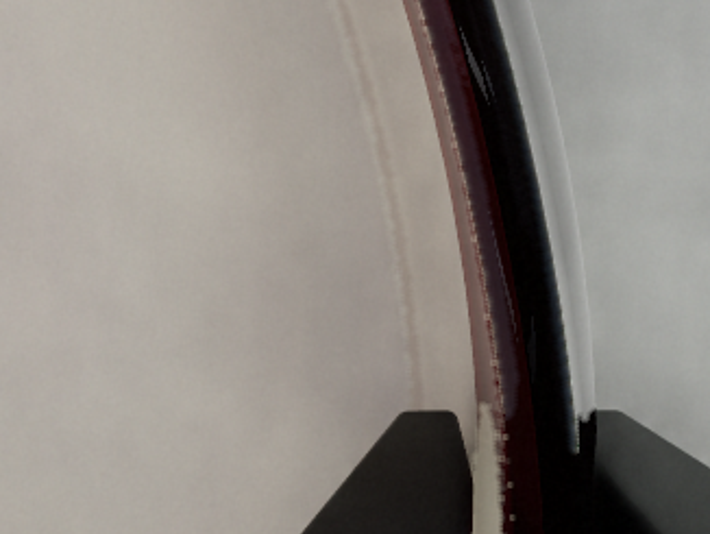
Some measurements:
Operator: I need to know which of pixel 223,192 and pixel 20,378 is farther from the camera.
Robot: Pixel 20,378 is the more distant one.
Operator: What's the distance from my viewpoint to pixel 669,70?
Robot: It's 17.6 centimeters away.
Operator: Please tell me whether pixel 467,419 or pixel 282,290 is farther from the camera.
Robot: It's pixel 282,290.
Operator: Tell me the distance from the camera to pixel 64,234.
Robot: It's roughly 16.1 centimeters from the lens.
Operator: How long would a straight line from pixel 669,70 to pixel 404,164 be?
Robot: 7.3 centimeters
Operator: Tell me the distance from the viewpoint to pixel 404,164.
Robot: 11.3 centimeters from the camera.
